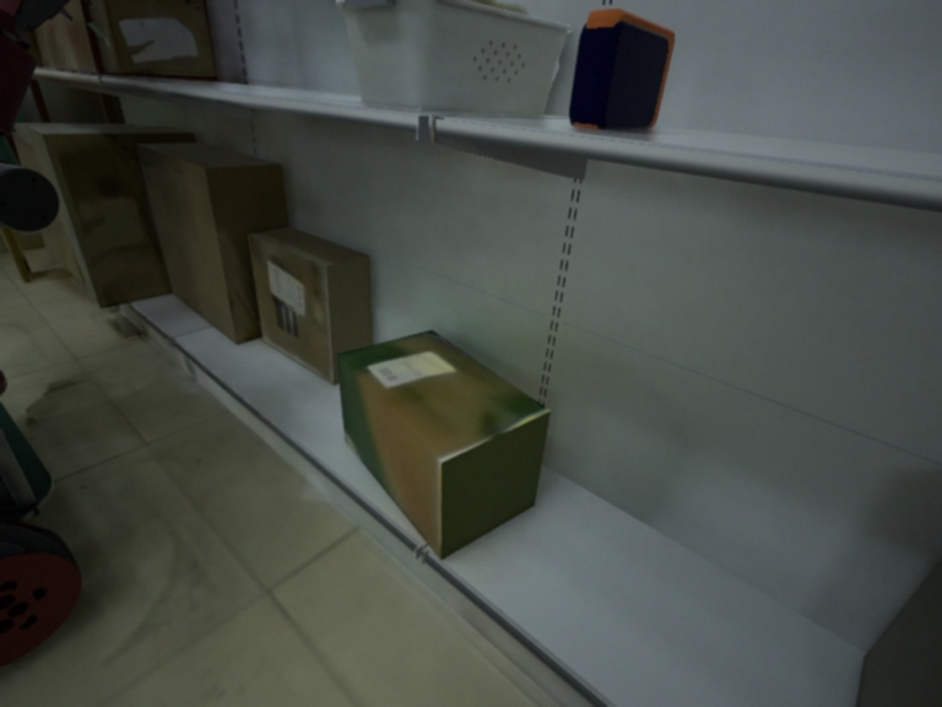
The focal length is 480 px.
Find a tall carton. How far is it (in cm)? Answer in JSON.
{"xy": [90, 158], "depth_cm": 119.8}
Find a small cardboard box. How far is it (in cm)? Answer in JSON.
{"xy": [302, 322], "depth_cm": 106.3}
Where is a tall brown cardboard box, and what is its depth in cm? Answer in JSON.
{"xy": [182, 195], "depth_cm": 113.5}
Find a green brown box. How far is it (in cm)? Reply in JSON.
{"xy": [423, 397], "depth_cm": 71.6}
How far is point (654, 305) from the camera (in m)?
0.647
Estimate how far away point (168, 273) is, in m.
1.400
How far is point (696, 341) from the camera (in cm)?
62.6
